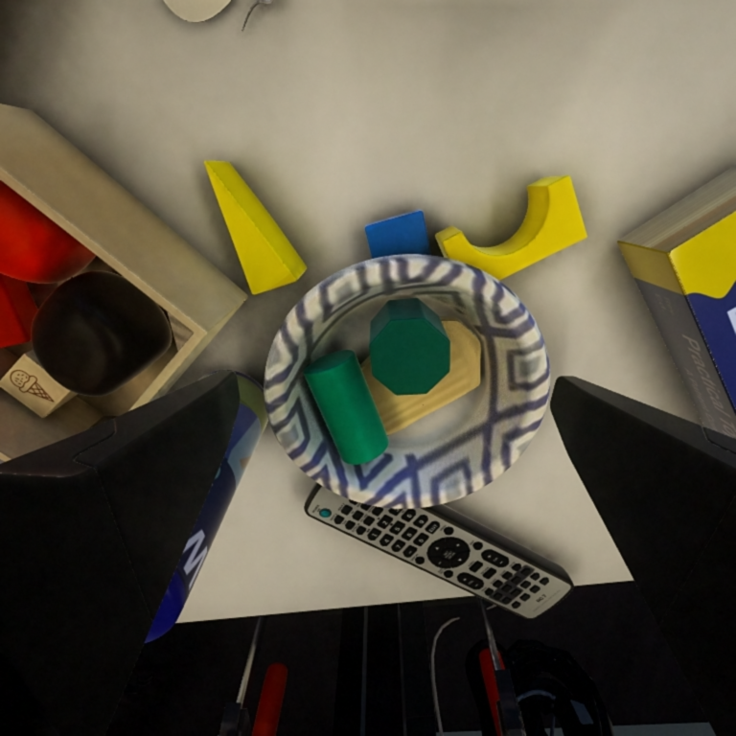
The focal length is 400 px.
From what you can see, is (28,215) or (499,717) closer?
(28,215)

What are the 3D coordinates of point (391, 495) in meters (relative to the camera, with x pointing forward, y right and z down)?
(0.240, 0.014, 0.077)

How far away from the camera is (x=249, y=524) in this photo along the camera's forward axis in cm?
30.1

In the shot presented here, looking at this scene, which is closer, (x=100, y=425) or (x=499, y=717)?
(x=100, y=425)

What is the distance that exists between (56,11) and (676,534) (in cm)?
28.8

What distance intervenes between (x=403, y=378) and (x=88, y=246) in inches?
5.61

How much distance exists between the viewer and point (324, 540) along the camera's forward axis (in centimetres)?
30.7

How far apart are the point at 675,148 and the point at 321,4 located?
17.8 cm

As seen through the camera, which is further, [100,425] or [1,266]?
[1,266]

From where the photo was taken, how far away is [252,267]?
0.634ft

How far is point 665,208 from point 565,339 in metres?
0.080

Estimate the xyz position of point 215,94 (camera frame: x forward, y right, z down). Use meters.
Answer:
(0.188, -0.072, -0.128)

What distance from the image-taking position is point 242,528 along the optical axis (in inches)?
11.94

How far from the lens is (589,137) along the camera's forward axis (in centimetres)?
19.3

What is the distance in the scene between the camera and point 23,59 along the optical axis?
184 millimetres

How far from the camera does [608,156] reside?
0.196 m

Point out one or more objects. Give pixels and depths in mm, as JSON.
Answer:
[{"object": "black toy", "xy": [129, 329], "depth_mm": 191}, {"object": "yellow block", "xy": [254, 233], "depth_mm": 187}, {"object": "green toy block", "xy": [403, 356], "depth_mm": 189}, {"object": "remote control", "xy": [478, 547], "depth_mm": 276}]

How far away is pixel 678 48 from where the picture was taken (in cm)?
17.8
